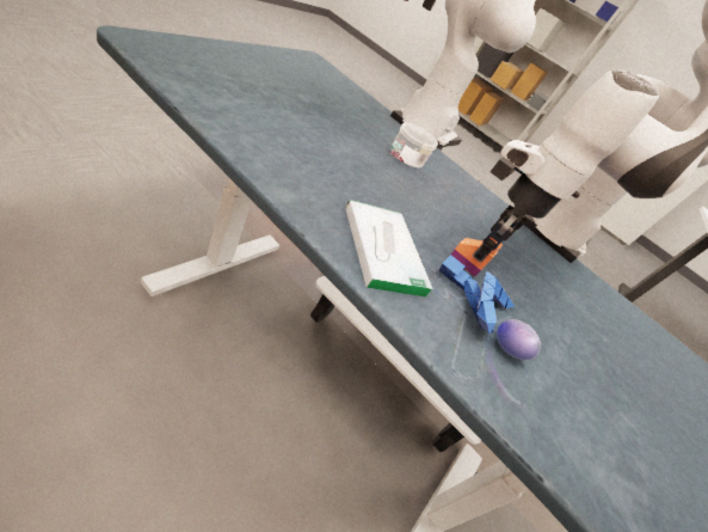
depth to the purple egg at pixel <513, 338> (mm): 596
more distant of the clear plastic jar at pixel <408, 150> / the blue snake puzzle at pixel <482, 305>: clear plastic jar
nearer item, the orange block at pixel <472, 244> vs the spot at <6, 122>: orange block at pixel <472, 244>
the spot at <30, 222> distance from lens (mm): 1257
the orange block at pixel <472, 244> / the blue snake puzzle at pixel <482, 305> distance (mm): 179
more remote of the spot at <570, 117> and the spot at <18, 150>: spot at <18, 150>
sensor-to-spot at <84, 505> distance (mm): 849
